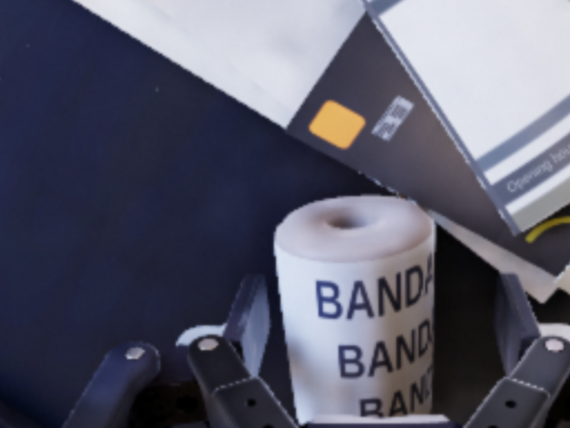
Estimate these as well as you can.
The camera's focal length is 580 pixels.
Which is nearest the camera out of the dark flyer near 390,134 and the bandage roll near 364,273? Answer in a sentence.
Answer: The closer one is the bandage roll.
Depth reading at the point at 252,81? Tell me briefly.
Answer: 174 mm or so.
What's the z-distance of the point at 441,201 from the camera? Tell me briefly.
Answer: Maybe 177 mm.
